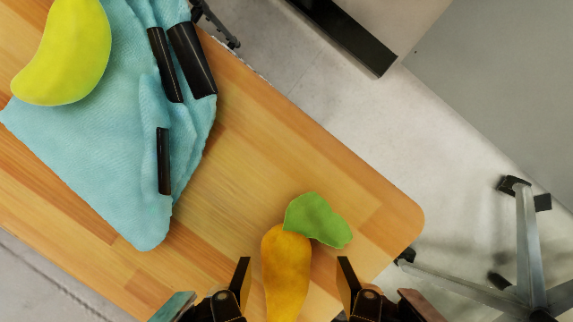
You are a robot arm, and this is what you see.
Question: If I want the jaws centered on the orange carrot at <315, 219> vertically in the wrist view, how far up or down do I go? Measure in centimetres. Tell me briefly.
Answer: Should be 2.8 cm up.

Question: How far is the point at <277, 101> displaced sideways from the gripper fingers? Measure in centimetres. Tell me briefly.
Answer: 1.2 cm left, approximately.

Question: Is the arm lined up on the point at <336, 241>, give or take 2 cm?
Answer: No.

Question: The orange carrot: left or right of the hand? Tell me briefly.
Answer: Looks like right.

Question: Which way should you move, and how far in each direction, so you point directly at the point at <4, 230>? Measure in centimetres. Answer in a sentence.
Answer: Adjust 25.9 cm left and 0.6 cm up.

Question: how much up/down does the arm need to go, in the tool frame, to face the point at <277, 101> straight on
Measure in centimetres. Tell me briefly.
Answer: Should be 11.7 cm up.

